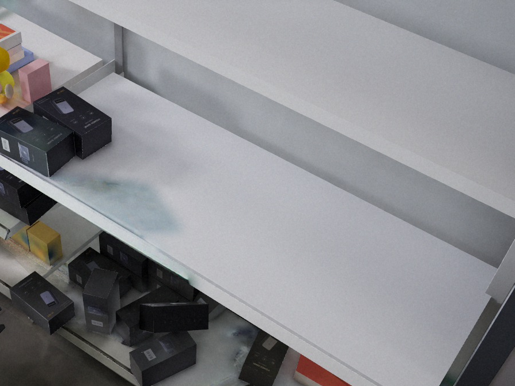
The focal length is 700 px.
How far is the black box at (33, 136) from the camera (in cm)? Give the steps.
True size ≈ 12.7 cm
Edges: (20, 163), (43, 117)
Apparent size = √((43 - 20)² + (163 - 117)²) = 51 px
Distance from the camera = focal length × true size / apparent size = 700 × 12.7 / 51 = 174.3 cm
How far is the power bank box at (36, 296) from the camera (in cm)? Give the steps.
True size ≈ 19.4 cm
Edges: (19, 282), (66, 322)
Apparent size = √((66 - 19)² + (322 - 282)²) = 62 px
Distance from the camera = focal length × true size / apparent size = 700 × 19.4 / 62 = 219.0 cm
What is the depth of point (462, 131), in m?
1.205
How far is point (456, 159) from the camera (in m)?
1.149
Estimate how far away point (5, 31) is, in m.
1.879
